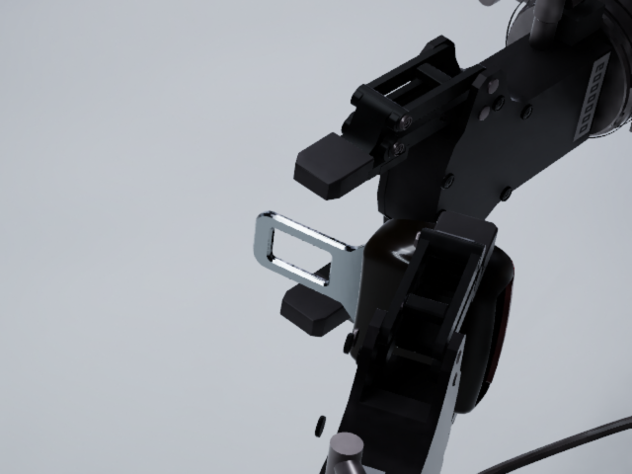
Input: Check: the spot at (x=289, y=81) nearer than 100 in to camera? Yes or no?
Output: yes
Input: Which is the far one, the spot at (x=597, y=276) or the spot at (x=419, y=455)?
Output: the spot at (x=597, y=276)
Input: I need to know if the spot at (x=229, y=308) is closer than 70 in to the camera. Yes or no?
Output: yes
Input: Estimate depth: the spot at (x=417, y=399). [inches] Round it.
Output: 20 in
